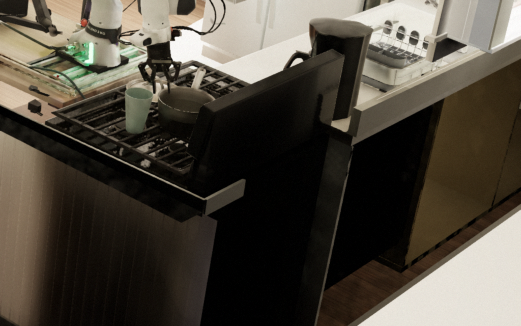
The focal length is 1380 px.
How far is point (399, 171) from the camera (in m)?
5.22
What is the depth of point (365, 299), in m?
5.51
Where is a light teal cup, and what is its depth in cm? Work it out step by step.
Pixel: (139, 113)
Endpoints: (139, 87), (139, 133)
Size in the image = 133 − 87 = 46 px
Actual size ≈ 14.5 cm
Distance = focal length × actual size / size in the image = 1380 × 14.5 / 46 = 435.0 cm
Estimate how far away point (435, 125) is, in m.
5.28
